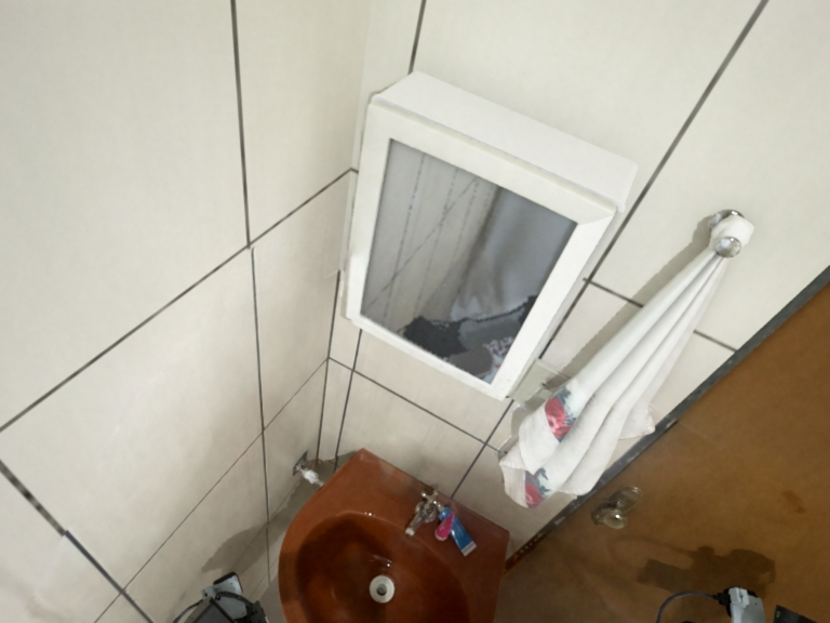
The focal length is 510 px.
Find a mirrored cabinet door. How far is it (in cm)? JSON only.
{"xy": [510, 237], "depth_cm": 57.7}
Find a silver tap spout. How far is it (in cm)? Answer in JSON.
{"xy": [430, 515], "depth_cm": 120.6}
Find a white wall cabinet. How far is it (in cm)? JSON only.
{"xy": [569, 160], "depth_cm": 55.0}
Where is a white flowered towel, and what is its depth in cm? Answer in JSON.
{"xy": [593, 420], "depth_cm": 75.8}
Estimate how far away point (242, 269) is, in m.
0.633
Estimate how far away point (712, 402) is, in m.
0.740
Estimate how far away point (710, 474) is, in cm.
82.7
